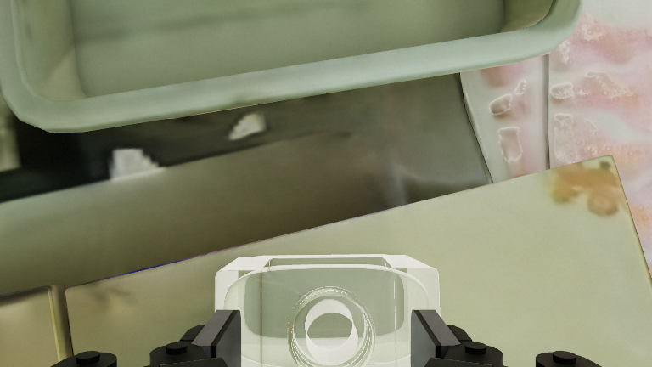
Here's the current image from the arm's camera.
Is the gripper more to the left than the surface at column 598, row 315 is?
yes
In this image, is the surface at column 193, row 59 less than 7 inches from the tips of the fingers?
no
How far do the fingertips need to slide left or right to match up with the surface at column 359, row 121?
Roughly 1.2 inches to the right for the surface at column 359, row 121.
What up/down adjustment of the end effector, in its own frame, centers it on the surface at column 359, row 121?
The up/down offset of the surface at column 359, row 121 from the tool axis, in gripper coordinates, is 3.5 inches up.
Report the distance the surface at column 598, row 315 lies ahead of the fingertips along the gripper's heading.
7.0 inches more.
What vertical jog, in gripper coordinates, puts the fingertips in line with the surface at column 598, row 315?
The up/down offset of the surface at column 598, row 315 from the tool axis, in the gripper frame, is 1.6 inches down.
